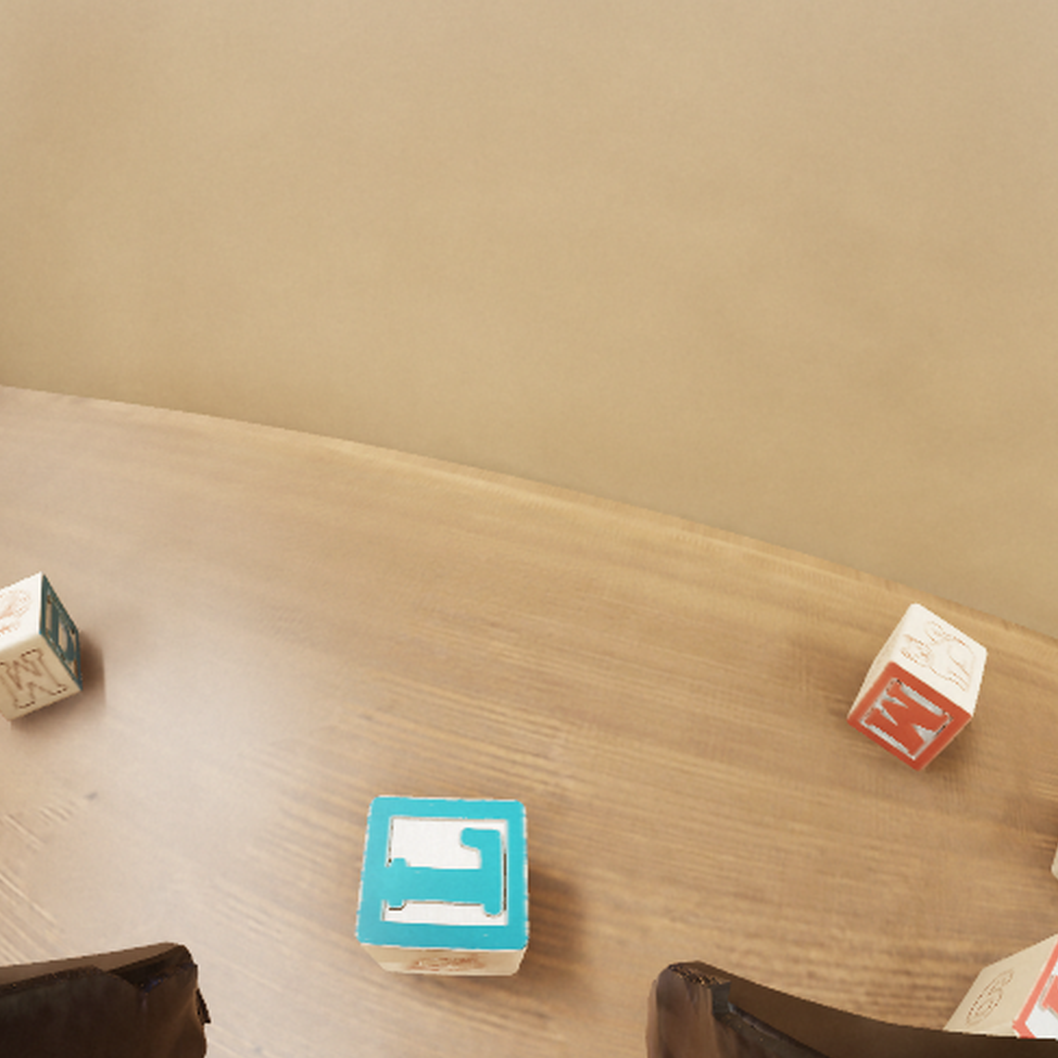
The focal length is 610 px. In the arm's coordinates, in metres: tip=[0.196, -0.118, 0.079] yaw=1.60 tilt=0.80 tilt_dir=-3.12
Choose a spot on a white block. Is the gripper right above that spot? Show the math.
White block: at (31, 672)
Spot straight below the gripper: (444, 1032)
Gap right in the picture ~ -0.127 m
Gap up in the picture ~ 0.077 m
Picture right, in the arm's axes = (cos(yaw), sin(yaw)) = (cos(1.60), sin(1.60)) = (-0.029, 1.000)
Picture up, in the arm's axes = (-sin(yaw), cos(yaw)) = (-1.000, -0.029)
Move = gap right * picture right + gap up * picture up = -0.127 * (-0.029, 1.000) + 0.077 * (-1.000, -0.029) = (-0.073, -0.129) m
New position = tip + move = (0.196, -0.118) + (-0.073, -0.129) = (0.123, -0.247) m
Length of the move = sqrt((-0.073)**2 + (-0.129)**2) = 0.148 m
Lined up (within 0.02 m)? 0.148 >= 0.02, so no
